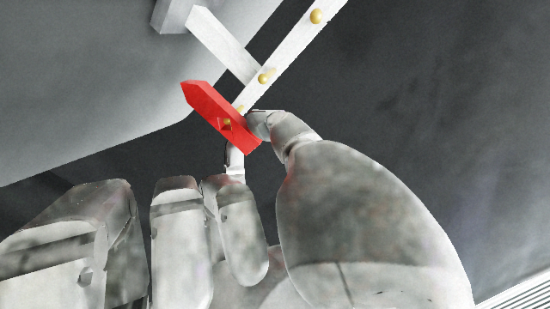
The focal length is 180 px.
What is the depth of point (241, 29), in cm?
25.7
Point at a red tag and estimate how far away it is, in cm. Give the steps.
Location: (212, 106)
Edge pixels: (183, 80), (257, 146)
Size in pixels = sqrt((257 - 183)**2 + (146 - 80)**2) = 99 px
Actual size ~ 6.4 cm
Depth = focal length * actual size / size in pixels = 180 * 6.4 / 99 = 11.6 cm
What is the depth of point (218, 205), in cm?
6.6
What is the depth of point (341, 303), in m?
0.04
